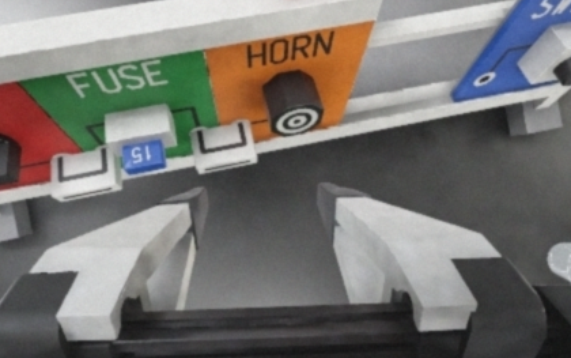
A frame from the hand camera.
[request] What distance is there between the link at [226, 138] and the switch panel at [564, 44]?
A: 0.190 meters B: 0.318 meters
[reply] A
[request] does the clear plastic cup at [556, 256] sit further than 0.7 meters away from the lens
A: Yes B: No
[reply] B
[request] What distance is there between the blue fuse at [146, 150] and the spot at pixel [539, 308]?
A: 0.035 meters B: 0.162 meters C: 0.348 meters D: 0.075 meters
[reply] B
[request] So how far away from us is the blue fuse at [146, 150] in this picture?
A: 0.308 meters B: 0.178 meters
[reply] B
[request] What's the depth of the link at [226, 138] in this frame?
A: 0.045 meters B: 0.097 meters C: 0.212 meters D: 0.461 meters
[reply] C
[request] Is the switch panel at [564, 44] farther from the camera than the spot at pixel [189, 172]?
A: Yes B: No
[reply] B
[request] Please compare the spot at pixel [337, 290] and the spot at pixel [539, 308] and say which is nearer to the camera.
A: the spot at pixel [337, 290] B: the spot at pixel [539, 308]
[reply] B
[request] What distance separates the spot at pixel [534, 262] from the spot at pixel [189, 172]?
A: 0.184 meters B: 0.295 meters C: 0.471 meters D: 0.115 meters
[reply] B
